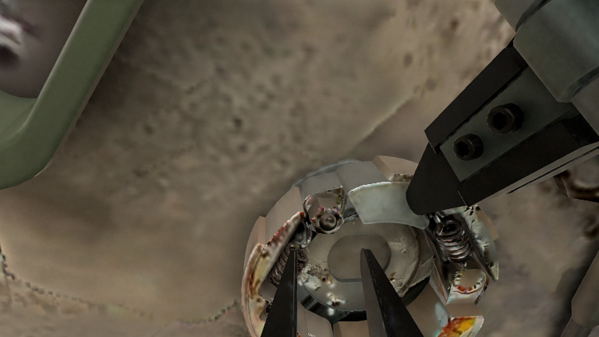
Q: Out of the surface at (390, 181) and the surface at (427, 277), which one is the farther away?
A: The surface at (427, 277).
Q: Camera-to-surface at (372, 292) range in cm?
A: Around 7.8 centimeters.
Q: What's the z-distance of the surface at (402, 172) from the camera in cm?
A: Around 10.9 centimeters.
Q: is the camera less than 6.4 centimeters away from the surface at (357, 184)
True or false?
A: False.
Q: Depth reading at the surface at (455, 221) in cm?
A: Around 12.1 centimeters.
